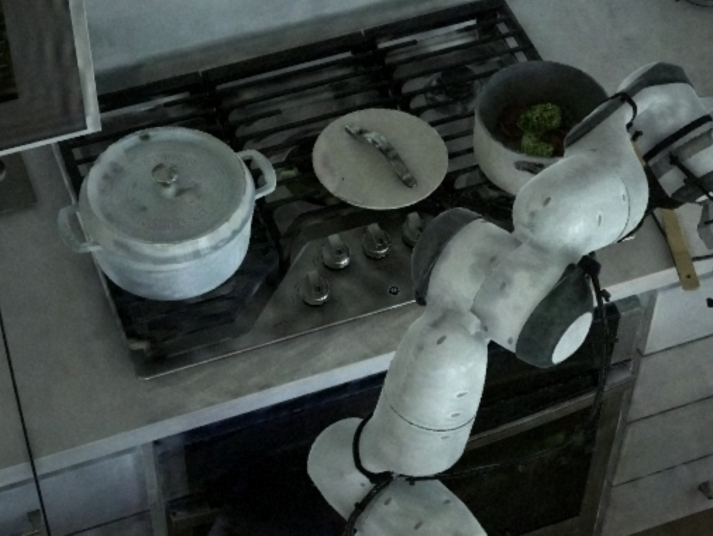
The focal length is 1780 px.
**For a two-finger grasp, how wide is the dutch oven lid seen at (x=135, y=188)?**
0.24 m.

